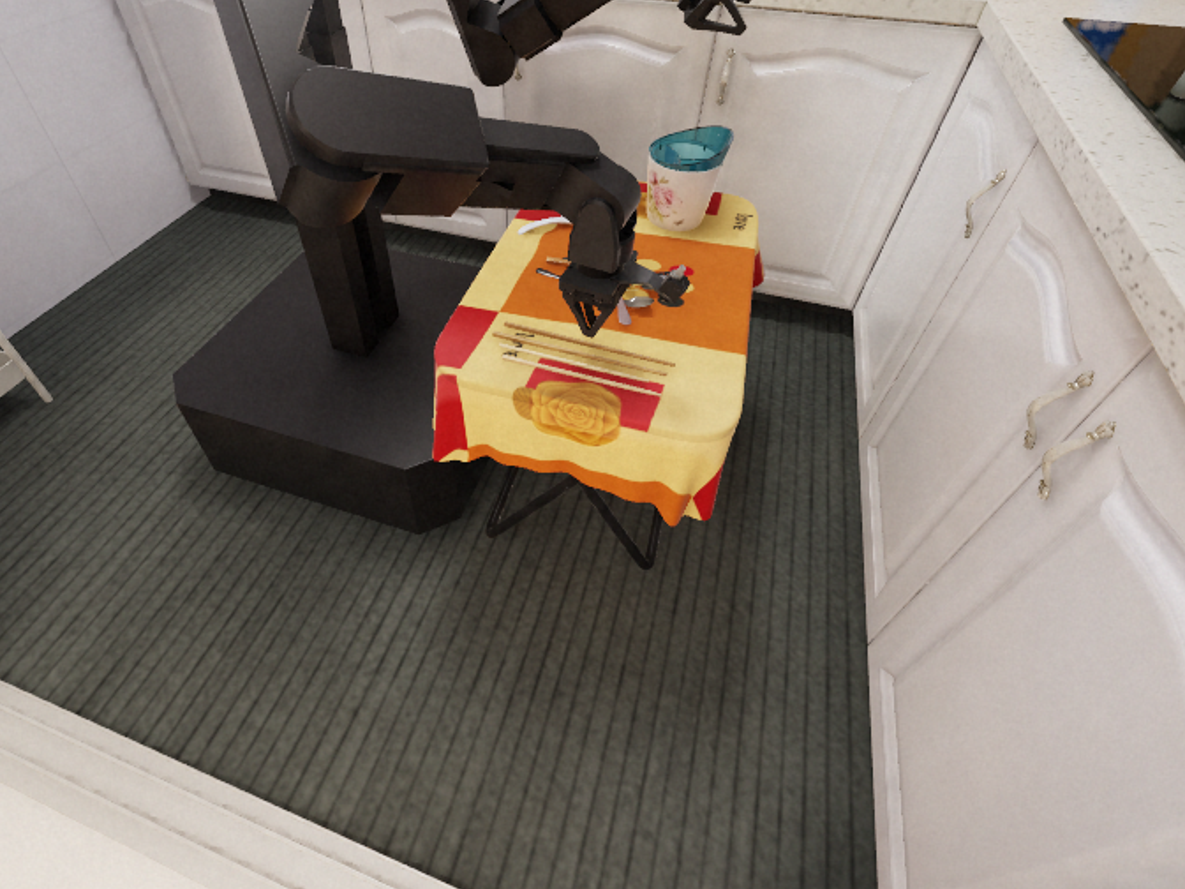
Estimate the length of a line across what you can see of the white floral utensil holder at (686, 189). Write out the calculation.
Real span ≈ 10.4 cm
Opposite edges: (647, 190), (710, 198)
Span in pixels = √((710 − 647)² + (198 − 190)²) = 64 px
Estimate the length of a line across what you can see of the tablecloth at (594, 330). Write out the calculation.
Real span ≈ 41.6 cm
Opposite edges: (465, 294), (745, 372)
Span in pixels = √((745 − 465)² + (372 − 294)²) = 291 px
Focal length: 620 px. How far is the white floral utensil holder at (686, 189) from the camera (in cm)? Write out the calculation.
Depth = focal length × real span ÷ span in pixels = 620 × 10.4 ÷ 64 = 100.8 cm
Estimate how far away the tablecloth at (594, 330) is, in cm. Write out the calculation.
Depth = focal length × real span ÷ span in pixels = 620 × 41.6 ÷ 291 = 88.6 cm
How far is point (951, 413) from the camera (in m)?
0.91
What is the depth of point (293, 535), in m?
1.26
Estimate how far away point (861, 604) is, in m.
1.16
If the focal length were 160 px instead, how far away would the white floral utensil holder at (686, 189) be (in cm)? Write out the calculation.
Depth = focal length × real span ÷ span in pixels = 160 × 10.4 ÷ 64 = 26.0 cm
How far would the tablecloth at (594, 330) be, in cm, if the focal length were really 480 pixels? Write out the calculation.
Depth = focal length × real span ÷ span in pixels = 480 × 41.6 ÷ 291 = 68.6 cm
